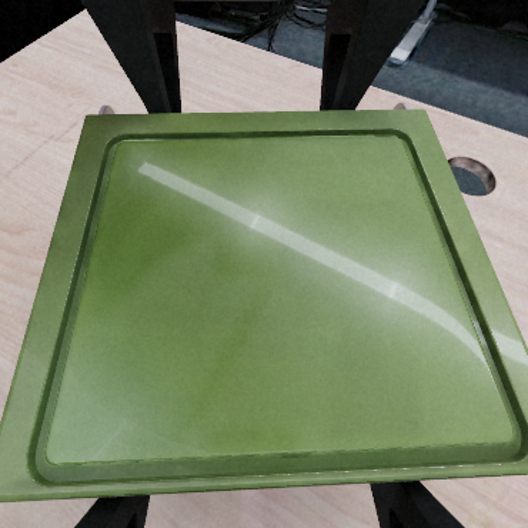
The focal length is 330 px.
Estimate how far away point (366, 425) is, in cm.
8.1
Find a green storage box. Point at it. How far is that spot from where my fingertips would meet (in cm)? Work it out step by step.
Where the fingertips would meet: pixel (259, 460), depth ~ 10.5 cm
Green storage box: pixel (287, 278), depth ~ 10.0 cm
Forward = object depth - fingertip depth = 10.0 - 10.5 = -0.5 cm
Right of the fingertips ~ 0.8 cm
Down from the fingertips ~ -5.8 cm
Distance = sqrt(forward**2 + right**2 + down**2) = sqrt((-0.5)**2 + 0.8**2 + (-5.8)**2) = 5.9 cm
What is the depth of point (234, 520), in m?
0.193
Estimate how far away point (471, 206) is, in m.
0.311
